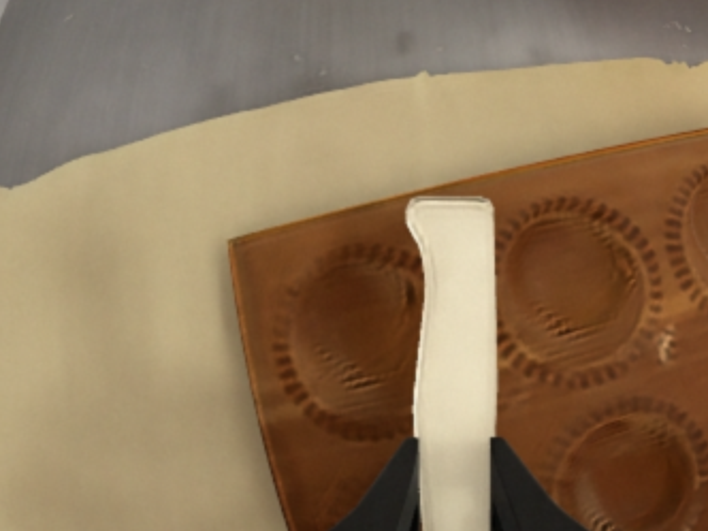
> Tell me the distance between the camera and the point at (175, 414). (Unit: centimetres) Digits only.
17.7
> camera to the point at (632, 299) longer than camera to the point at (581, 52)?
No.
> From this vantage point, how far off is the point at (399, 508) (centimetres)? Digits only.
7.1
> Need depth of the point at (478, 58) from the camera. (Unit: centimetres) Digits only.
18.5
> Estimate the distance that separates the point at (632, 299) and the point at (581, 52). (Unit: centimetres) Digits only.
11.2
